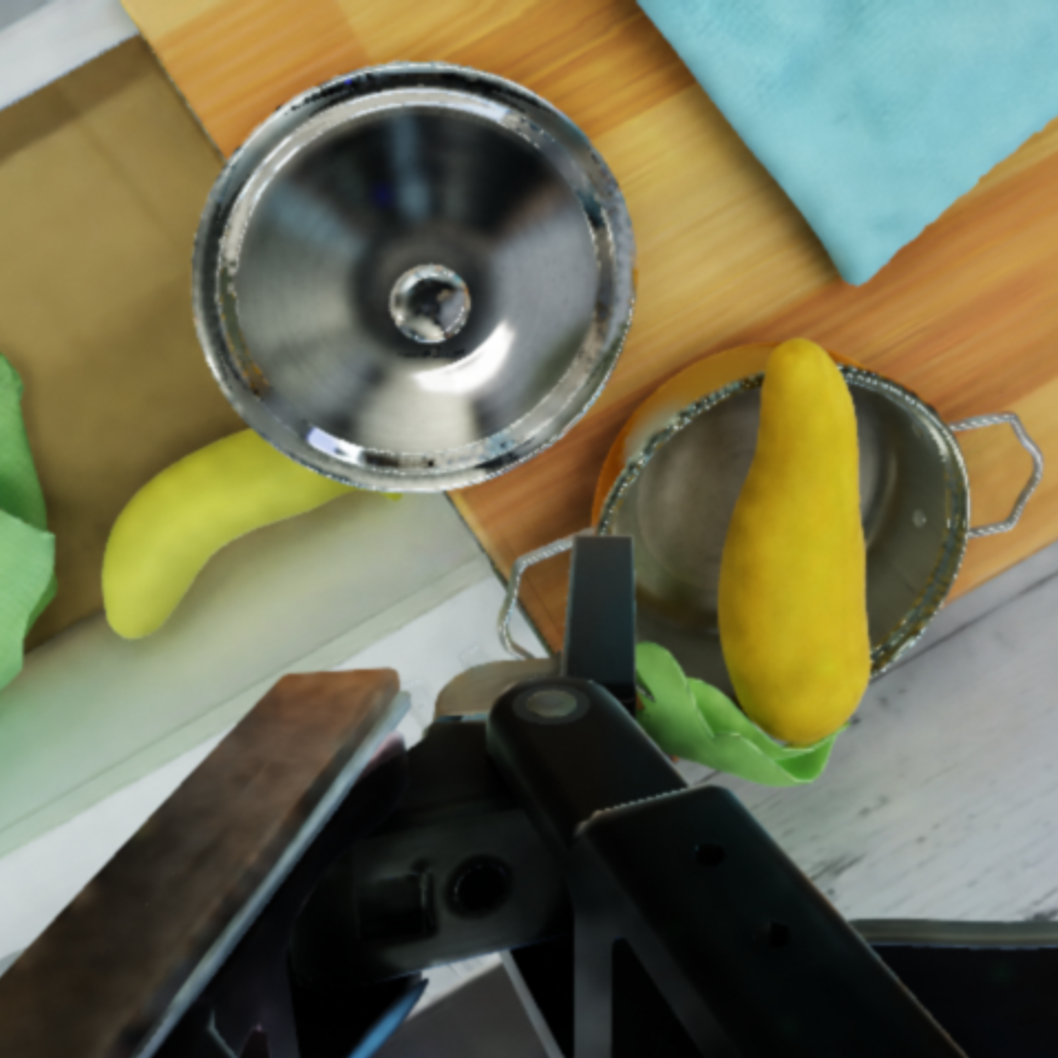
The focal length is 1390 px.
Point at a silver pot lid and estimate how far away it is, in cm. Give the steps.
Location: (442, 290)
Edges: (190, 276), (637, 276)
Size in pixels = 637 − 190 = 447 px
Real size ≈ 9.8 cm
Depth = focal length × real size / size in pixels = 1390 × 9.8 / 447 = 30.5 cm
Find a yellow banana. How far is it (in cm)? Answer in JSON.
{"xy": [206, 515], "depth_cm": 39.4}
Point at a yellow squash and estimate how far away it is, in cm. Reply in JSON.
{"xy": [778, 540], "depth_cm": 31.3}
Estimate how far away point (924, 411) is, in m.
0.329
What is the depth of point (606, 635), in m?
0.139
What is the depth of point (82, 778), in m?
0.366
